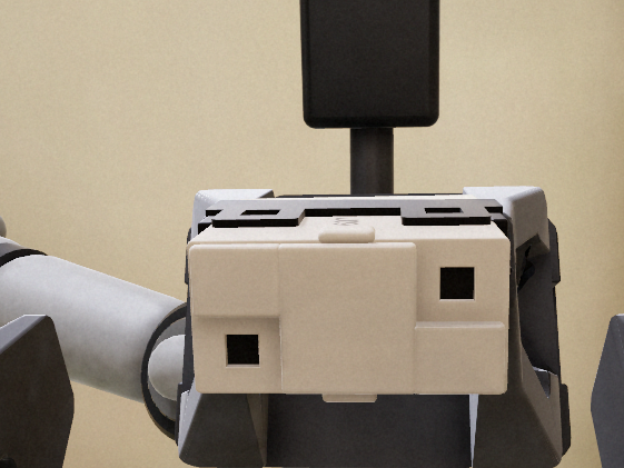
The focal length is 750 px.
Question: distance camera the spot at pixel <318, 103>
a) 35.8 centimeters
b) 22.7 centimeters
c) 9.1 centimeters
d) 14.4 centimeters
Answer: b) 22.7 centimeters

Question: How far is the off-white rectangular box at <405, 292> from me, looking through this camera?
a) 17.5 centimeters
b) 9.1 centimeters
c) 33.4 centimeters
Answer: b) 9.1 centimeters

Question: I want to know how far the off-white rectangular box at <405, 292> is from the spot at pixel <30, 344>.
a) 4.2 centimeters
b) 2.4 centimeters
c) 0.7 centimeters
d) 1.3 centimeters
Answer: a) 4.2 centimeters

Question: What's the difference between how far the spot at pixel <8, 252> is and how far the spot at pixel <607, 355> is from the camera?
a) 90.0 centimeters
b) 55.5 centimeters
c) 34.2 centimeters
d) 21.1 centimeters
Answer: c) 34.2 centimeters

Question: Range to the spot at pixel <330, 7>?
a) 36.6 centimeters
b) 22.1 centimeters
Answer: b) 22.1 centimeters

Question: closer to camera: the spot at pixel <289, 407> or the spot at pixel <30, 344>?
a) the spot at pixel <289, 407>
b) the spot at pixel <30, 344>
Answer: b) the spot at pixel <30, 344>

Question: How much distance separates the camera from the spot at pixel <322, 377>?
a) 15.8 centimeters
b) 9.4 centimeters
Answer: b) 9.4 centimeters

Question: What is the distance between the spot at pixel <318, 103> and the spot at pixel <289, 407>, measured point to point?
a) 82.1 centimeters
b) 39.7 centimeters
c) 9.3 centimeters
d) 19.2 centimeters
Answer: c) 9.3 centimeters

